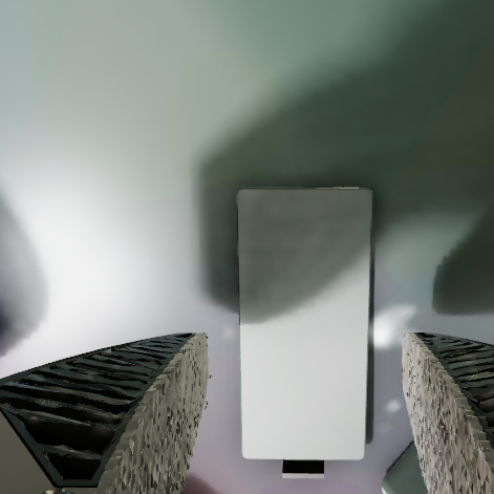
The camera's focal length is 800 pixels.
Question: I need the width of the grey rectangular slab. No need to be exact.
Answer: Roughly 0.03 m

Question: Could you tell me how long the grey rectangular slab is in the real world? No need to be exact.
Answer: Roughly 0.07 m

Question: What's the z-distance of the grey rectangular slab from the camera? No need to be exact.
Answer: Roughly 0.18 m

